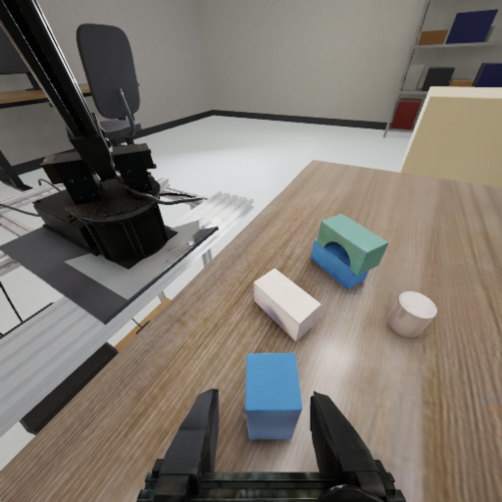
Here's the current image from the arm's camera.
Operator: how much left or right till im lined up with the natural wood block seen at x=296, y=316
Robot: 3.1 cm to the right.
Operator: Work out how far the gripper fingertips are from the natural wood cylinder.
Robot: 14.6 cm.
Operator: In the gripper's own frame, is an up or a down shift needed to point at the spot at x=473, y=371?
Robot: Down.
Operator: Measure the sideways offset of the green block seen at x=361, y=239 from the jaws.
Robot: 9.8 cm to the right.
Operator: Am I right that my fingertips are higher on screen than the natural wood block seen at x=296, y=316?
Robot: No.
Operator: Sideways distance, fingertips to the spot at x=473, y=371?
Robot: 17.0 cm to the right.
